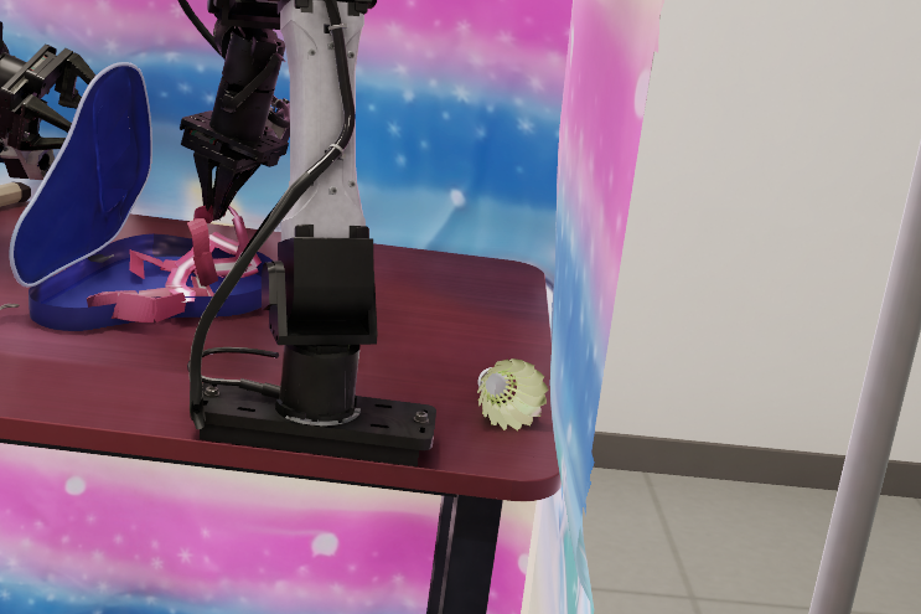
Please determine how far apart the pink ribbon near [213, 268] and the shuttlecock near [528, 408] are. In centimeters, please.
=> ~40 cm
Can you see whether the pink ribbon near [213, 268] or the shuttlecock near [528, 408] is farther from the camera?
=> The pink ribbon
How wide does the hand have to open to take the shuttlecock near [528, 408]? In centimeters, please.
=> ~6 cm
